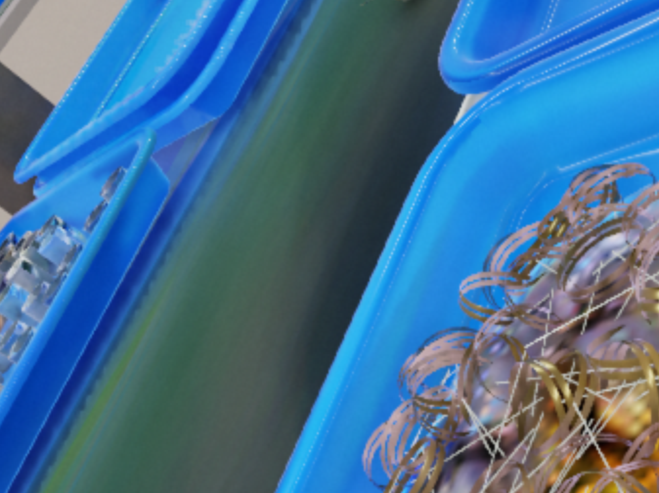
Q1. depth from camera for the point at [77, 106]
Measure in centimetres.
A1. ~94.5 cm

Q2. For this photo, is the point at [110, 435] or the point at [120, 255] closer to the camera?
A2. the point at [110, 435]

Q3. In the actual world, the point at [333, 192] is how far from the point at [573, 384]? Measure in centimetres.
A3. ~29.0 cm

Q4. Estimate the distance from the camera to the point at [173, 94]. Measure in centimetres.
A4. ~71.3 cm

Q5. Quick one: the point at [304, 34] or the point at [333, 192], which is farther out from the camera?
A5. the point at [304, 34]

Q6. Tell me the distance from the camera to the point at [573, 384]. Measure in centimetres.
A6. ~23.2 cm

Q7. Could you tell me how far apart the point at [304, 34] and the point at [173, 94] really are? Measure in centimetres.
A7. ~10.0 cm

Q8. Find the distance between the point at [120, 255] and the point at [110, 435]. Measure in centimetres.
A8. ~15.6 cm

